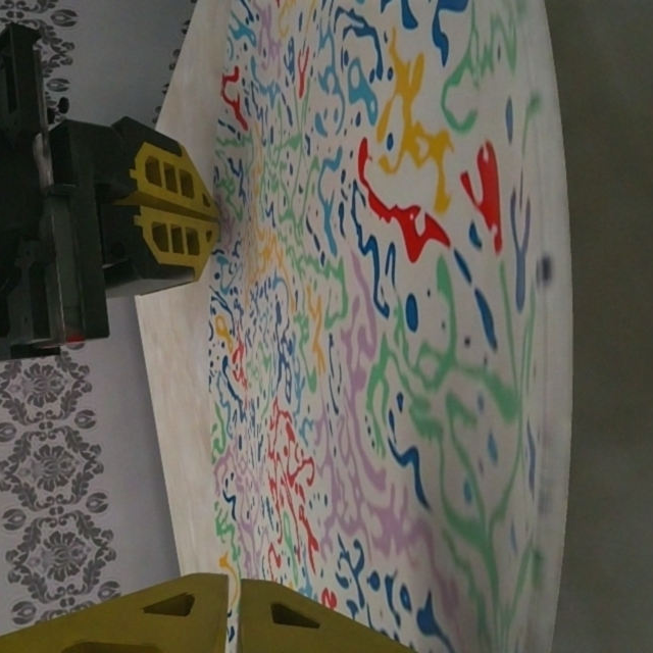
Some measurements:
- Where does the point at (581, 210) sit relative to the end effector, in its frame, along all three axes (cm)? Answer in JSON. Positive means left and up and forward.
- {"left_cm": -5.9, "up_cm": 4.3, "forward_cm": 5.4}
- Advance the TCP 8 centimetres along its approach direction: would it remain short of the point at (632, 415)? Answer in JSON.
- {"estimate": false}
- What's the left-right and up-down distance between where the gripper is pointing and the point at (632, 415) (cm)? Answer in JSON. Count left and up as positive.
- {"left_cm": -6.6, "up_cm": 1.2}
